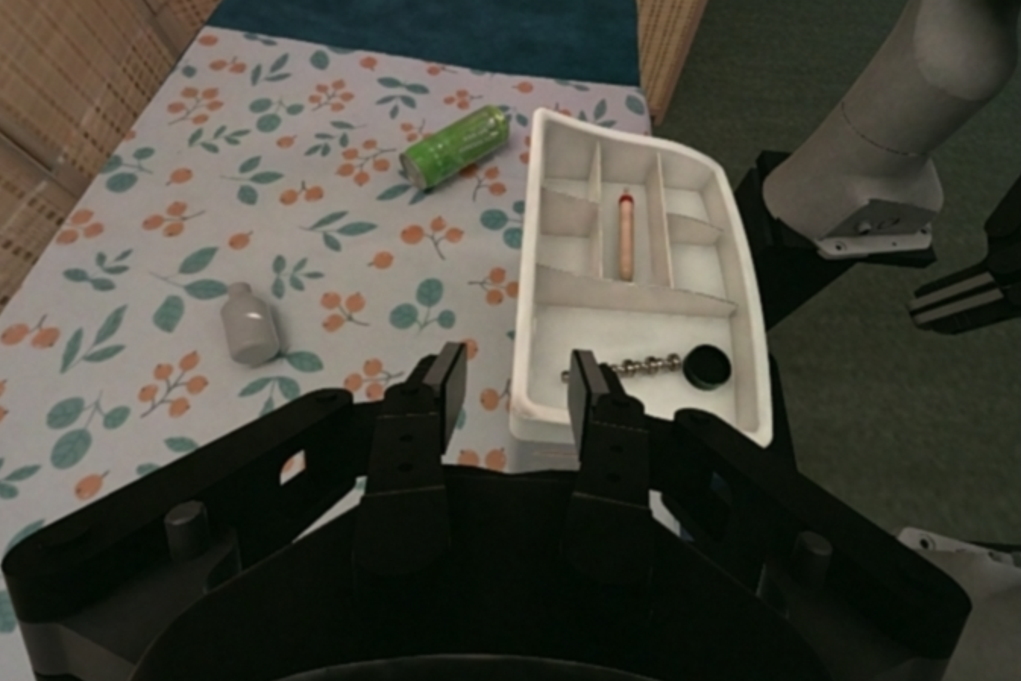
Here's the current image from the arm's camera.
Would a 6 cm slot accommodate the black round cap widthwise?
Yes
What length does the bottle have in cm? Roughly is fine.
Maybe 9 cm.
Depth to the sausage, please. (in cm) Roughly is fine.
Depth: 31 cm.
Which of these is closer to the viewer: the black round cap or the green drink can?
The black round cap is the nearer one.
